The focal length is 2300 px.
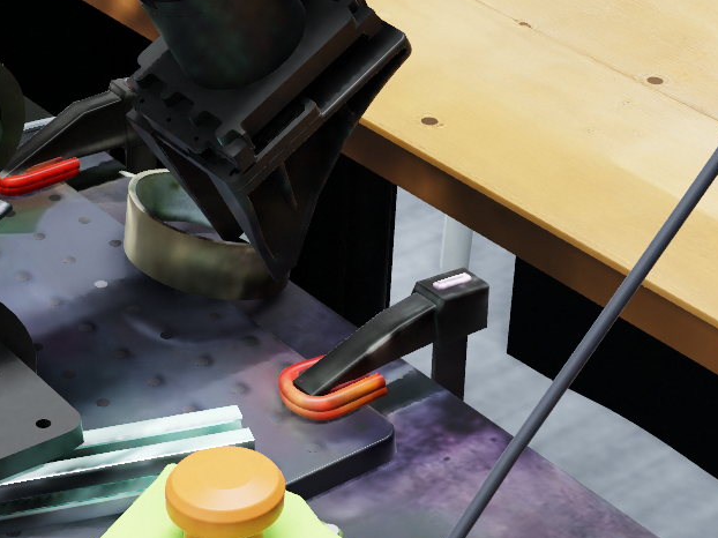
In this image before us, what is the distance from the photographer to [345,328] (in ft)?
3.381

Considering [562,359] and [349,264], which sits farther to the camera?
[562,359]

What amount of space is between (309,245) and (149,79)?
1.303m

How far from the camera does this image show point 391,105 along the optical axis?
3.868 feet

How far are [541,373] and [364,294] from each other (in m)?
0.428

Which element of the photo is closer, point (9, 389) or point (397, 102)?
point (9, 389)

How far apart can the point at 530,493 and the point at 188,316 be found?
17.7cm

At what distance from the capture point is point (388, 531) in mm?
909

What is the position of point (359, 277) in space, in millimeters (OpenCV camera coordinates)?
(1, 8, 2109)

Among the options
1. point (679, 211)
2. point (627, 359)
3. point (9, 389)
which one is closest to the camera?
point (679, 211)

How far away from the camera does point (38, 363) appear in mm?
974

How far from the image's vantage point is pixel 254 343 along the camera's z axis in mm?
994

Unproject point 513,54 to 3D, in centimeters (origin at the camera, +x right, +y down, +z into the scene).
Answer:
(8.3, -11.5, 123.4)

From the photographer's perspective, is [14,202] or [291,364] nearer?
[291,364]

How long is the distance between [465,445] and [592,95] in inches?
11.79

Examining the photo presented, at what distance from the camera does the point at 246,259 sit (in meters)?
1.019

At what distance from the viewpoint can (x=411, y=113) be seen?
1173 mm

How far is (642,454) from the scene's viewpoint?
238.1 cm

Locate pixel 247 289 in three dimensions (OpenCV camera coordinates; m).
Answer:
(-0.050, 0.009, 1.026)

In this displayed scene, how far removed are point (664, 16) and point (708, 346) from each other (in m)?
0.305

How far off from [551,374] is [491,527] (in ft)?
5.158

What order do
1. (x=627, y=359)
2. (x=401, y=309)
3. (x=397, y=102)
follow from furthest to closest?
1. (x=627, y=359)
2. (x=397, y=102)
3. (x=401, y=309)

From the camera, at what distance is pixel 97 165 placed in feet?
3.754
